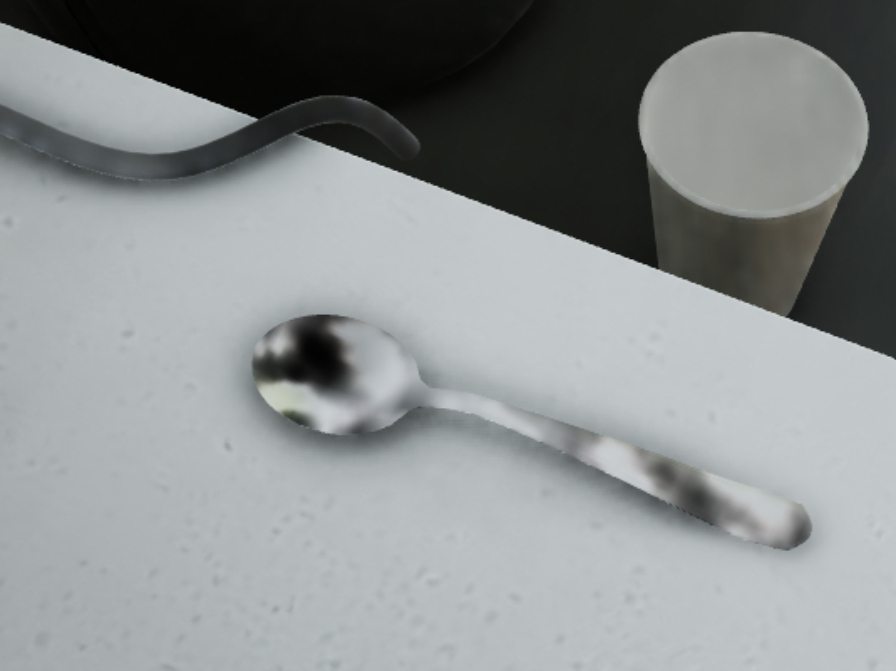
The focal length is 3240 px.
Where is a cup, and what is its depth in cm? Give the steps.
Location: (781, 149)
Opposite edges: (638, 121), (840, 197)
Size in the image = sqrt((840 - 638)^2 + (197 - 121)^2) = 216 px
True size ≈ 8.4 cm
Depth = focal length * true size / size in the image = 3240 * 8.4 / 216 = 126.0 cm
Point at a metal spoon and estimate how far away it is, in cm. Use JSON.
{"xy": [305, 365], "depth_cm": 90.0}
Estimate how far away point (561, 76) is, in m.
1.424
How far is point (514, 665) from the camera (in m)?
0.854
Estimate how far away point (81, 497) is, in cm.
88.5
